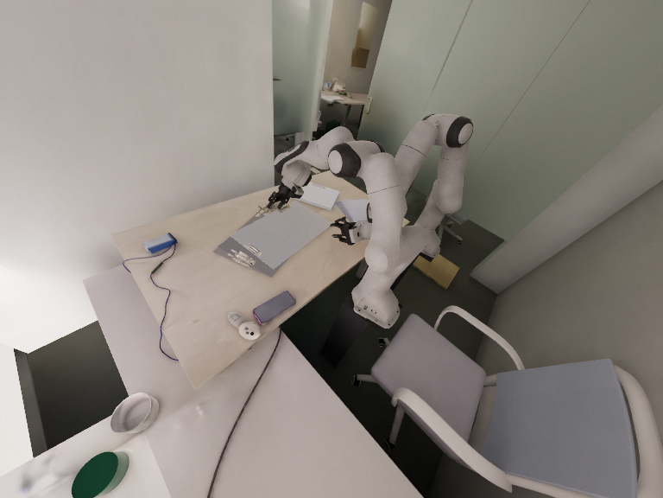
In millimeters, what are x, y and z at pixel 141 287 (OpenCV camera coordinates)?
(-726, 147, 788)

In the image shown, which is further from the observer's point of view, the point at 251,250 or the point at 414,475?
the point at 414,475

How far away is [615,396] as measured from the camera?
65.5 cm

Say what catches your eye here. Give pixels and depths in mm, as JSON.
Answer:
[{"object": "grey open folder", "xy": [234, 245], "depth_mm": 1003}, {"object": "phone", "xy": [263, 313], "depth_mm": 796}, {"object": "white cup", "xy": [142, 416], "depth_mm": 613}, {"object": "green round tin", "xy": [121, 466], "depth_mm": 523}]

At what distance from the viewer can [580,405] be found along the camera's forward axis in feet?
2.322

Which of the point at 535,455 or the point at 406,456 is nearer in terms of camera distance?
the point at 535,455

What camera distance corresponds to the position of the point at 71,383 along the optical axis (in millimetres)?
1106

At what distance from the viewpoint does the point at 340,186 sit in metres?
1.599

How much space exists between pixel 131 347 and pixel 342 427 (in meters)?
0.779

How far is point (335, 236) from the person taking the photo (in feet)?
3.543

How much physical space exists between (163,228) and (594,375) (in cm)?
184.8

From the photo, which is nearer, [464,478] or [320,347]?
[464,478]

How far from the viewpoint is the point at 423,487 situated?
1096 millimetres

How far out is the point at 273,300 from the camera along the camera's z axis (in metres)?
0.840

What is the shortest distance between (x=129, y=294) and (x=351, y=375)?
1292 millimetres

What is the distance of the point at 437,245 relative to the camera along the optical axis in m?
1.188

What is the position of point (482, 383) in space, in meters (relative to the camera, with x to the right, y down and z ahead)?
(0.776, 0.692, 1.065)

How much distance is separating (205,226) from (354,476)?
3.793 feet
